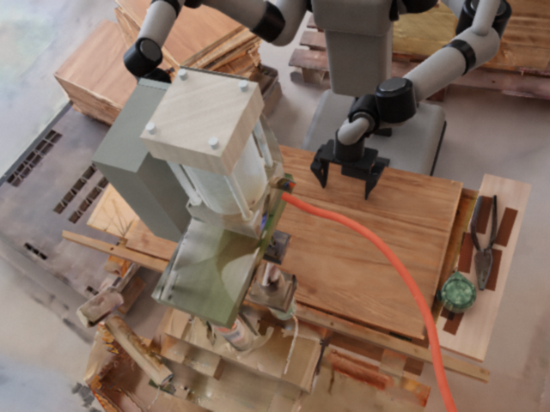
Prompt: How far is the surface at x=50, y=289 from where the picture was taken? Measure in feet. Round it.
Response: 7 ft.

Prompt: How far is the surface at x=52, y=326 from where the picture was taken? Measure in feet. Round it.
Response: 7 ft.

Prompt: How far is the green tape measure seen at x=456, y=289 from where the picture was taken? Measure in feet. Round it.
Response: 3 ft.

